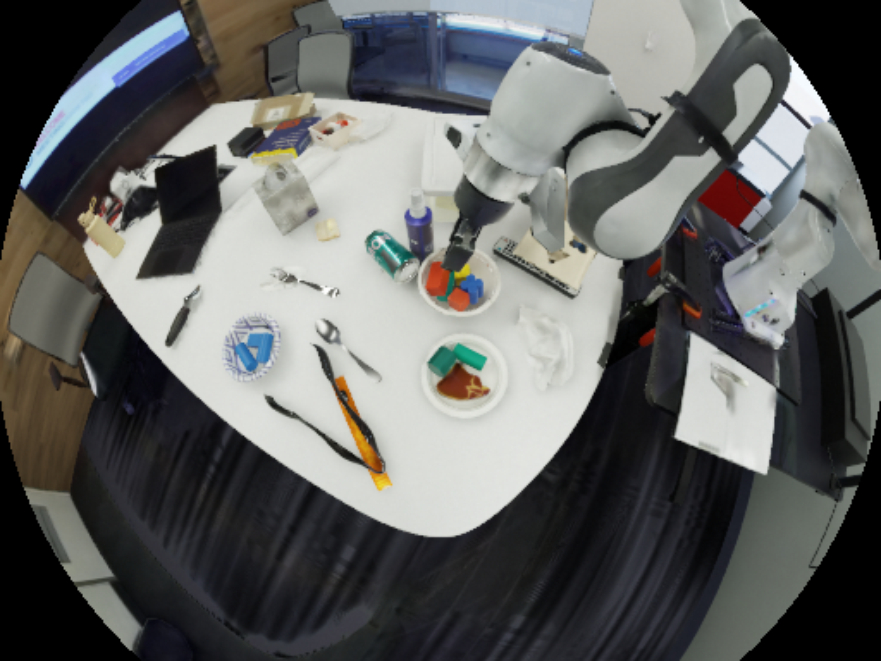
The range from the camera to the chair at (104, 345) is 89.1 centimetres.
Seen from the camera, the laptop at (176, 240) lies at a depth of 70.4 centimetres.
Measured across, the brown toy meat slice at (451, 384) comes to 6.3 centimetres.
